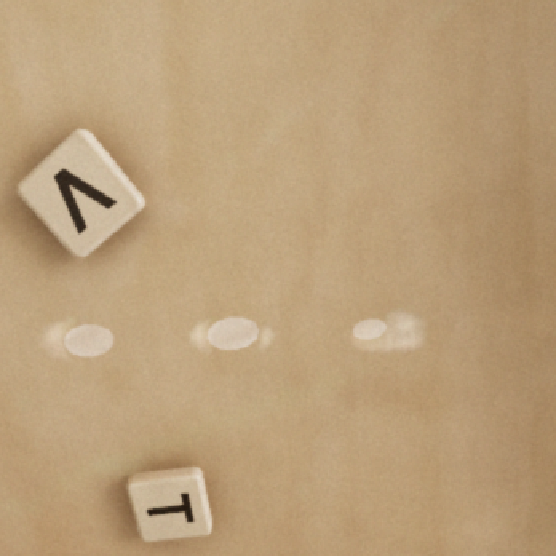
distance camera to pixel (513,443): 11.7 cm
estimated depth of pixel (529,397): 11.5 cm
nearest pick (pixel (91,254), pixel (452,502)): pixel (91,254)
